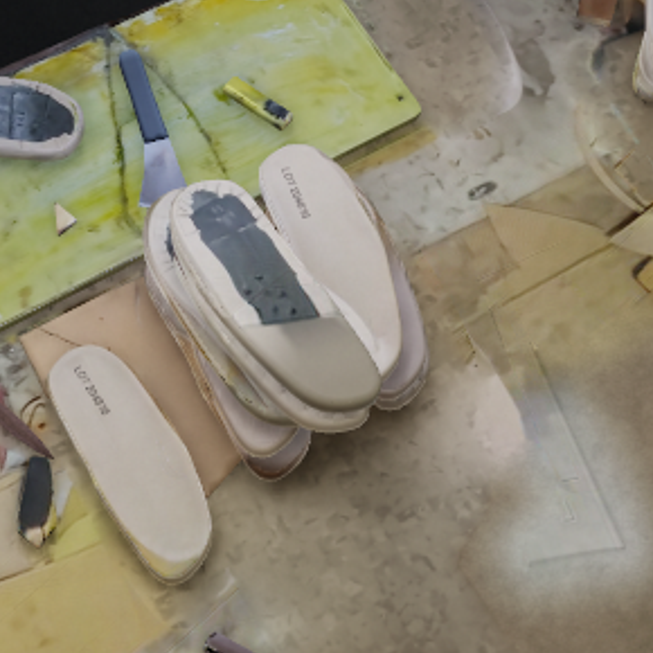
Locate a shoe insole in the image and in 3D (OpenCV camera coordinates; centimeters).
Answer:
[25,127], at (-30.8, -20.4, 156.3)

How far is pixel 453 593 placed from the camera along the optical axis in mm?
1410

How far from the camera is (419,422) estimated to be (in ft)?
4.864

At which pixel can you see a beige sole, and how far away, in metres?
(160, 512), 1.408 metres

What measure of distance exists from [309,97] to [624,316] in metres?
0.407

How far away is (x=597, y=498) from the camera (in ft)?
4.779

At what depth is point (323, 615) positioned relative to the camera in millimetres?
1396

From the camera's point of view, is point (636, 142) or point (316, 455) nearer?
point (316, 455)

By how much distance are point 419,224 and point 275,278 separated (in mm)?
262

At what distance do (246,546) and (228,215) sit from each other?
0.311 m

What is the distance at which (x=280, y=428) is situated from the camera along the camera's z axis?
1380 mm

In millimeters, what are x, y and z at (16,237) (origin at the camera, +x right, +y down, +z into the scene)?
(-312, -89, 1535)

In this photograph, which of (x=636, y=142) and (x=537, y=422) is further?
(x=636, y=142)

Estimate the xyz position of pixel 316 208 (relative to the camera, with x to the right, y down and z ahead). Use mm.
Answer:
(-10, -115, 1480)

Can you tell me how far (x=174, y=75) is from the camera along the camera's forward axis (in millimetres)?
1626

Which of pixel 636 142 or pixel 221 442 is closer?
pixel 221 442

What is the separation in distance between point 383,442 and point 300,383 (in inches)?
6.98

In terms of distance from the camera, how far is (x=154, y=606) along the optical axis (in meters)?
1.392

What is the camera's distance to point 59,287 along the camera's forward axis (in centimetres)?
151.4
